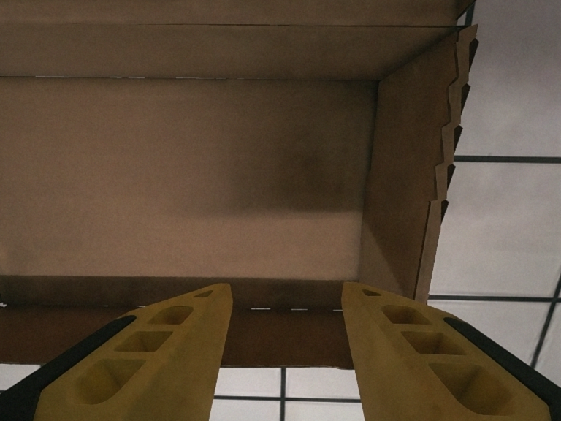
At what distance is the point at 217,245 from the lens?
0.14 meters

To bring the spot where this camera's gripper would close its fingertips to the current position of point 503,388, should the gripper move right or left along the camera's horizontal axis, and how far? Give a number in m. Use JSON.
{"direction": "right", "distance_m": 0.040}

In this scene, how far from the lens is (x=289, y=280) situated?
5.92 inches

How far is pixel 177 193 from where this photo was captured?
0.452 ft

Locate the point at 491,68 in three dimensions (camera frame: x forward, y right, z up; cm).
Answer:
(12.2, 12.4, 8.4)

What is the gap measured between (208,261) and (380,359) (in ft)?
0.40

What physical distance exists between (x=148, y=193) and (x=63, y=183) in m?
0.06

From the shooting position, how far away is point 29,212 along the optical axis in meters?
0.14

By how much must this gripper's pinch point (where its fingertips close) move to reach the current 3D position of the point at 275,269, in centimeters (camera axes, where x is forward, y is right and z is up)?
(5.5, -0.6, -0.6)

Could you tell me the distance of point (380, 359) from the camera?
0.186 feet

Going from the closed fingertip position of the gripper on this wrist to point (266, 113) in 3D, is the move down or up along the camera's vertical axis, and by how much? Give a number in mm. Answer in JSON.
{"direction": "up", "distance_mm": 95}

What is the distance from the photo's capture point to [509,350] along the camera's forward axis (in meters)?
0.16

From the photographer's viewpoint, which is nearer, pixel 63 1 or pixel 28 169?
pixel 63 1

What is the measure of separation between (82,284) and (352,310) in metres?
0.19

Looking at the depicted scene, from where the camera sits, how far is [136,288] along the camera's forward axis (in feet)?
0.50

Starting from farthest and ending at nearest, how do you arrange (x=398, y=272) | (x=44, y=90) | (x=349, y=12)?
(x=44, y=90), (x=398, y=272), (x=349, y=12)

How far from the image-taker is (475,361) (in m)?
0.04

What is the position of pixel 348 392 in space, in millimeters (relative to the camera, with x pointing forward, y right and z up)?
(175, 57, -153)

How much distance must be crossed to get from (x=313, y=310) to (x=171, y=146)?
0.493ft

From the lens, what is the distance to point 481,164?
134 mm

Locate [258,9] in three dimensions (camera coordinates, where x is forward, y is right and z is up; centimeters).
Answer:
(7.2, -0.8, 7.0)

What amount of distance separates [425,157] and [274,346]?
12.6 cm

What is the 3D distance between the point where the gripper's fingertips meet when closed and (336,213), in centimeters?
6.7

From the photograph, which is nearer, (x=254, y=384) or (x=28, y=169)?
(x=28, y=169)

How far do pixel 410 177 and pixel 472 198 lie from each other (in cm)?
8.2

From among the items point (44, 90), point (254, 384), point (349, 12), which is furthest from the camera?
point (254, 384)

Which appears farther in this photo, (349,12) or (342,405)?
(342,405)
